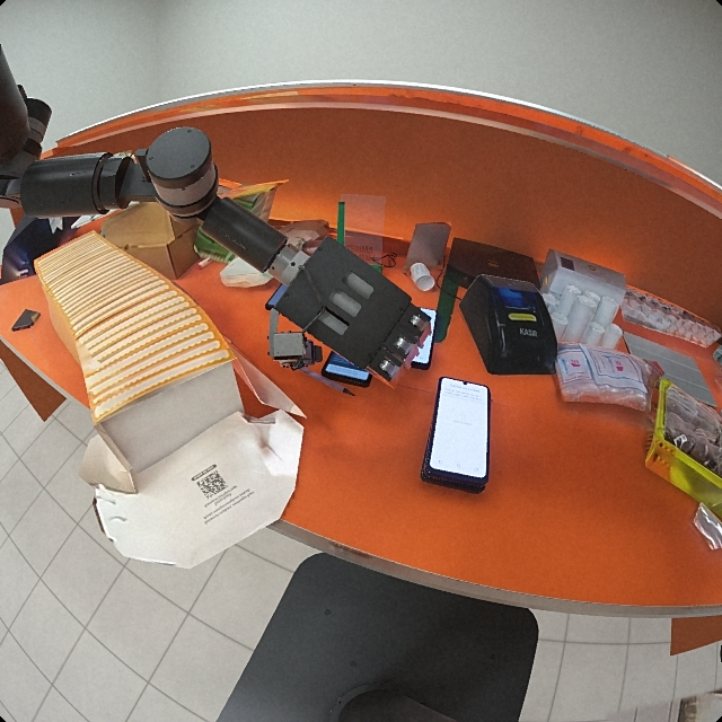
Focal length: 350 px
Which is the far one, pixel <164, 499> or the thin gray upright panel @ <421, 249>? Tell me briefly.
The thin gray upright panel @ <421, 249> is the farther one.
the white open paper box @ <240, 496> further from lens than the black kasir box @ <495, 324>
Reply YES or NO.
NO.
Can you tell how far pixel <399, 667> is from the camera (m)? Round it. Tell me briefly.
Depth: 0.50 m.
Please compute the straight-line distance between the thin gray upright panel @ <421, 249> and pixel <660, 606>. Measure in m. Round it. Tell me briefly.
Roughly 0.80 m in a straight line.
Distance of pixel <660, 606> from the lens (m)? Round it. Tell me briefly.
0.24 m or so.
